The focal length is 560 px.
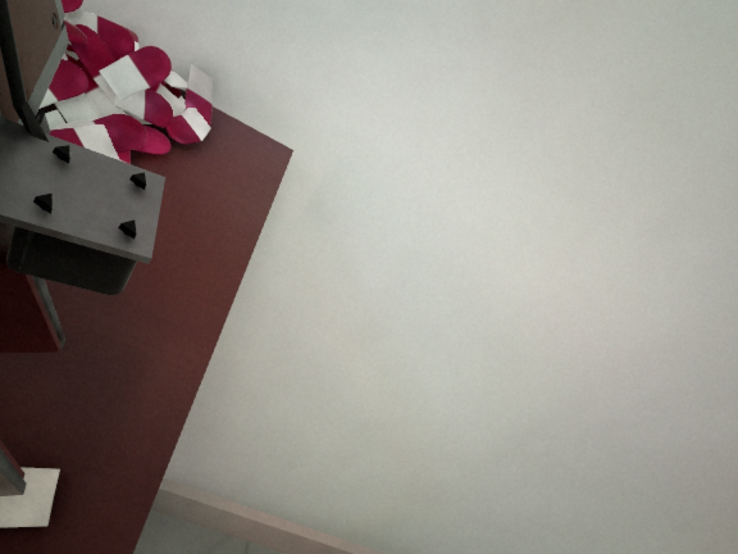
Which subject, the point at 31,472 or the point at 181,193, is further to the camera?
the point at 181,193

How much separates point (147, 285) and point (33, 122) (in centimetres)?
20.0

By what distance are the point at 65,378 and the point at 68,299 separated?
0.04 meters

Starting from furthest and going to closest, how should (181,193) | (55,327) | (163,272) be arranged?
(181,193)
(163,272)
(55,327)

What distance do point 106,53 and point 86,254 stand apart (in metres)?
0.30

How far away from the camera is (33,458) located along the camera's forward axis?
22.6 cm

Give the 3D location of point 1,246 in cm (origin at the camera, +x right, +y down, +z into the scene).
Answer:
(-10.6, -0.9, 15.8)

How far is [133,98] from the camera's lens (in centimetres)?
36.4

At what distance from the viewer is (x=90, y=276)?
4.81 inches

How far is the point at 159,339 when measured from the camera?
291 millimetres

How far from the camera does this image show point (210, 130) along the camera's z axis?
42.7 centimetres

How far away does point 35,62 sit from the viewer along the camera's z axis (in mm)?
140

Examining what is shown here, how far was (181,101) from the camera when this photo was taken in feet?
1.32

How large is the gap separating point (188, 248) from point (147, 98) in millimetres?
114

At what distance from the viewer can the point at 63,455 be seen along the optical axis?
232mm

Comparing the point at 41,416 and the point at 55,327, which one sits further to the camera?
the point at 41,416

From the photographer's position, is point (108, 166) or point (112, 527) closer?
point (108, 166)

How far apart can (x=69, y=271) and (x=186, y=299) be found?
0.656ft

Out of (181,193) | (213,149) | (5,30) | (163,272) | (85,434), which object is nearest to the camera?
(5,30)

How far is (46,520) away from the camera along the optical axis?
21.2cm

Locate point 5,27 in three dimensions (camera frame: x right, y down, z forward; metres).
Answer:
(-0.069, -0.047, 0.104)

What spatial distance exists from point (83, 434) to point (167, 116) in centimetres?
22.8

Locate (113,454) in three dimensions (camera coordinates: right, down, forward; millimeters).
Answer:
(-114, 78, 243)
